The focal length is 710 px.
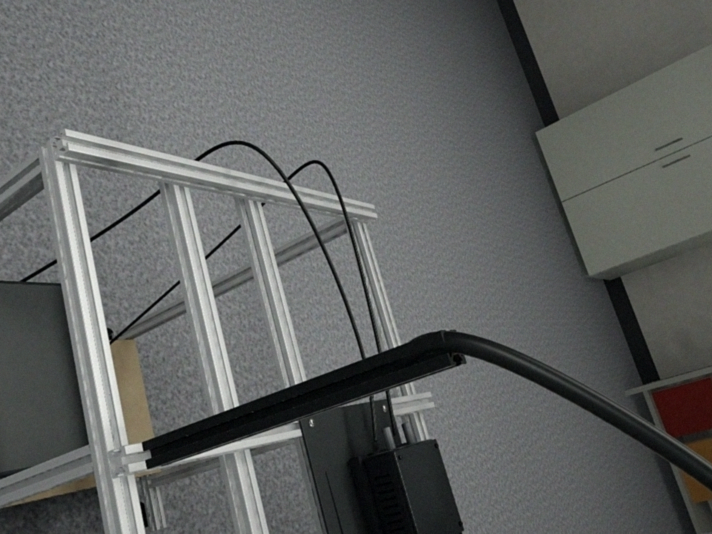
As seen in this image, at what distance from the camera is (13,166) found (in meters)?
1.242

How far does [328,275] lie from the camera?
1.919 meters

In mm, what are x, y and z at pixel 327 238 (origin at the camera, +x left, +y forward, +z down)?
(39, 968, -39)

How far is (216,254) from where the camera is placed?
1.583 m

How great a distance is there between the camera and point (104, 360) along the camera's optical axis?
54.3cm

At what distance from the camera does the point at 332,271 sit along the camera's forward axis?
723mm

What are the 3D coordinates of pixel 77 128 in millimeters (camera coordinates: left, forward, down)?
(547, 1393, -271)

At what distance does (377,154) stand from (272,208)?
28.53 inches

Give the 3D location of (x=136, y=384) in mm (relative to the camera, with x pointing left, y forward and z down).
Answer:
(362, 1171, 194)

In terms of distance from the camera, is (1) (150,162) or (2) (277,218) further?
(2) (277,218)

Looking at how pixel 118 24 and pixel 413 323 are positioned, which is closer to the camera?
pixel 118 24

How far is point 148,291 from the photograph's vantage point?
1385 mm

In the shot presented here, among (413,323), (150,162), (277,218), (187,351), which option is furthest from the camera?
(413,323)

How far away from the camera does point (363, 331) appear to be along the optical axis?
6.417 feet

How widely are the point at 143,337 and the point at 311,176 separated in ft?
2.794

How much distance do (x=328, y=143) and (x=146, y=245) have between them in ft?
2.951

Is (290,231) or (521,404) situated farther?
(521,404)

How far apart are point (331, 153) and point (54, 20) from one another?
92.2 centimetres

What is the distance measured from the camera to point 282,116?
80.09 inches

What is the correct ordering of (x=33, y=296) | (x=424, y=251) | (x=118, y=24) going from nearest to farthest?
(x=33, y=296)
(x=118, y=24)
(x=424, y=251)

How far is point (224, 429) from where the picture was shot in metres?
0.480

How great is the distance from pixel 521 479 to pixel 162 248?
1.539 meters

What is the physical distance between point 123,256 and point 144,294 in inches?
3.28
